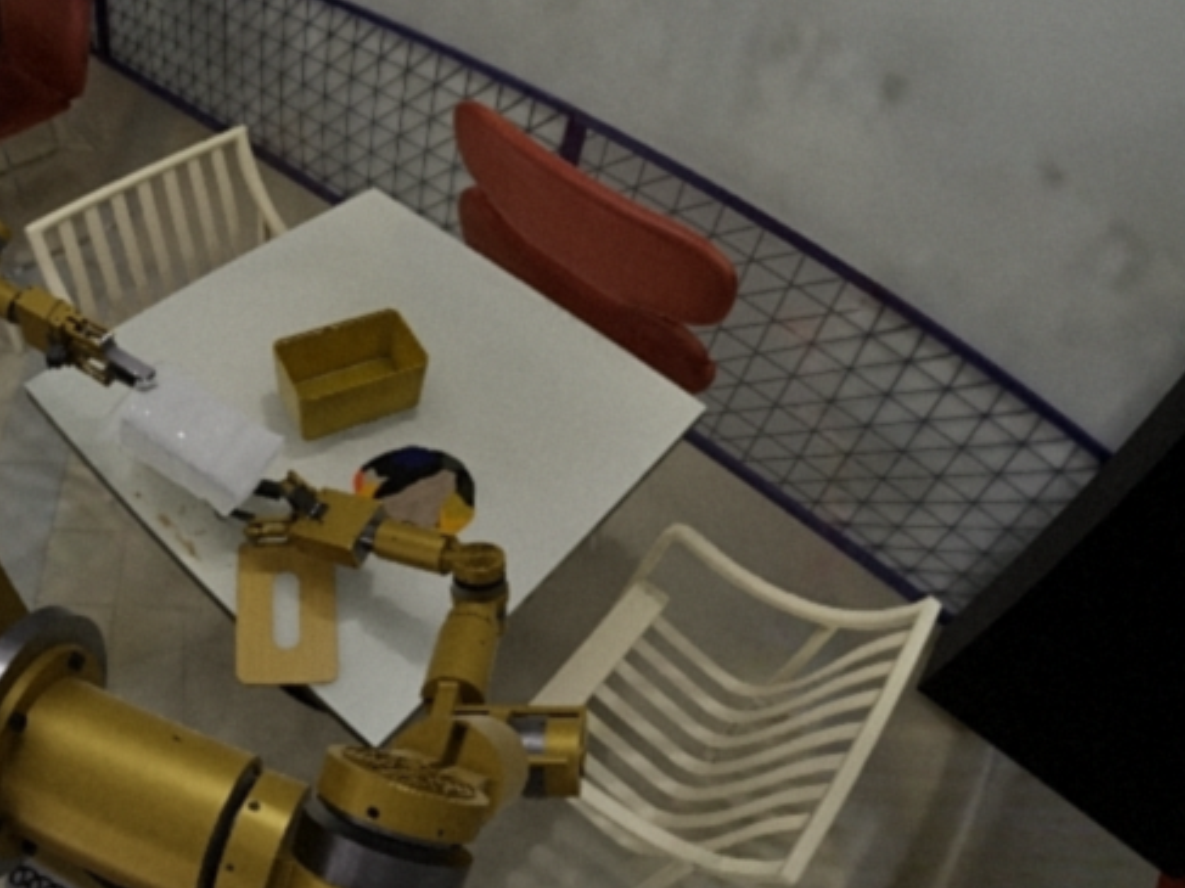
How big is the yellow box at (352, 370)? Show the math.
Real size ~ 22.5 cm
Opposite edges: (280, 395), (423, 347)
Apparent size = sqrt((423 - 280)**2 + (395 - 347)**2) = 151 px
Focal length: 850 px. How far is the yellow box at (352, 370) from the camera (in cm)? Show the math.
Distance from the camera = focal length * real size / apparent size = 850 * 22.5 / 151 = 126.7 cm
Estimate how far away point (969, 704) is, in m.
1.899
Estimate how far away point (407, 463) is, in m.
1.228
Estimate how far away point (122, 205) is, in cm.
146.7
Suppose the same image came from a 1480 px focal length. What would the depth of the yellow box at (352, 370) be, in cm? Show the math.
Distance from the camera = focal length * real size / apparent size = 1480 * 22.5 / 151 = 220.5 cm
